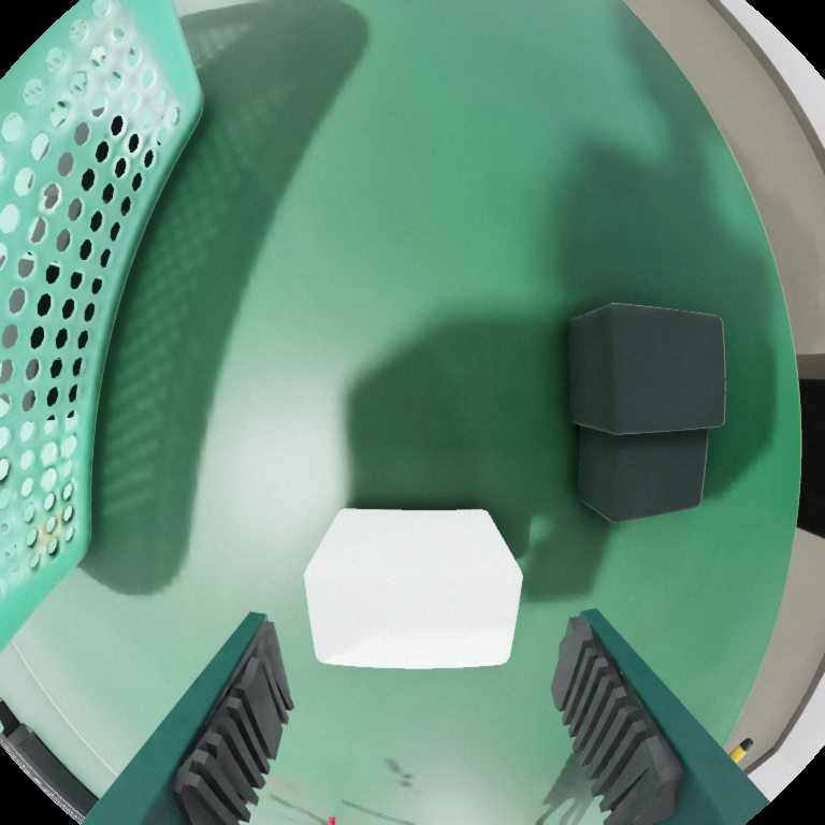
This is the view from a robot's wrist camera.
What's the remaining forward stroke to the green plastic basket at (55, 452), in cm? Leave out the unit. 2.5
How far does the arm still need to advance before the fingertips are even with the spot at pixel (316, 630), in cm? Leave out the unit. 0.9
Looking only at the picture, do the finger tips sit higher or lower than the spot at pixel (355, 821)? higher
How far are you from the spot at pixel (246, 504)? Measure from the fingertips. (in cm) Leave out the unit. 8.4
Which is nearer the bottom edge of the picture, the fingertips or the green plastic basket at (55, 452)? the fingertips
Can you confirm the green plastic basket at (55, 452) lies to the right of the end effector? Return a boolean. false
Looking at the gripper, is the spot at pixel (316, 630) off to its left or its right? left
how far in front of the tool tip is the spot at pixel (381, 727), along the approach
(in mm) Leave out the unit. 54
